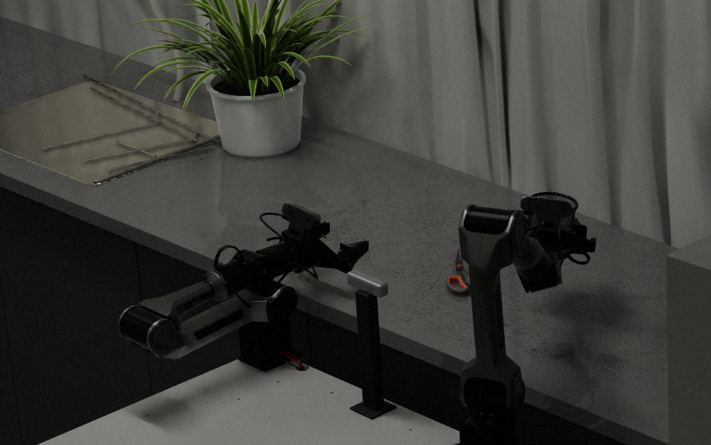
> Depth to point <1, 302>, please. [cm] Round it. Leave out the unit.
537
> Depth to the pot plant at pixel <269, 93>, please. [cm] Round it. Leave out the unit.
512
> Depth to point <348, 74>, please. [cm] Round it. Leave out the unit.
524
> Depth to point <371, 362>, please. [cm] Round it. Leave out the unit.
419
